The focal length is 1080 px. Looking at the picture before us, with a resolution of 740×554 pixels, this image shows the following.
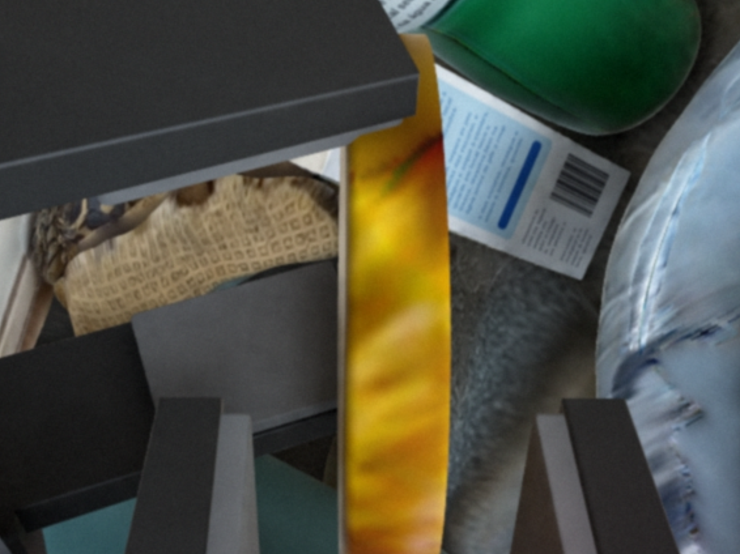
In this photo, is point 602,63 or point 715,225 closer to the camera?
point 715,225

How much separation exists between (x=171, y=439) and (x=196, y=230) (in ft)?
2.10

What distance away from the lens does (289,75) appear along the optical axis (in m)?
0.12

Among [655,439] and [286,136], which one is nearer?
[286,136]

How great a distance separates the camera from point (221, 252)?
2.396ft

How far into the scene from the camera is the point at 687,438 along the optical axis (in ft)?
0.91

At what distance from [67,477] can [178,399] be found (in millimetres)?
65

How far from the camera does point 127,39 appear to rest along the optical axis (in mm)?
119

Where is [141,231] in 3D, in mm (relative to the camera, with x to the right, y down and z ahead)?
(-164, -32, 768)

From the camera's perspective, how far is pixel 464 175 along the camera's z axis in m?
0.43

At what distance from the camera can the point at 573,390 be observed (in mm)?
551

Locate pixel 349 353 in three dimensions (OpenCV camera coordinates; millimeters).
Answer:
(-2, 8, 116)

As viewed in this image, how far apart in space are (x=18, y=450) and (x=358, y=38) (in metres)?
0.09

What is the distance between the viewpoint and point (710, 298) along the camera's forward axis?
306mm

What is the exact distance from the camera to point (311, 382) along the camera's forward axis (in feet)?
0.57

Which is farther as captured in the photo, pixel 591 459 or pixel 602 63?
pixel 602 63

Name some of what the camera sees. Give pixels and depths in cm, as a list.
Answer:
- round lid [374,481]: 11.8 cm

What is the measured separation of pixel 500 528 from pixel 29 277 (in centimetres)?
49.8
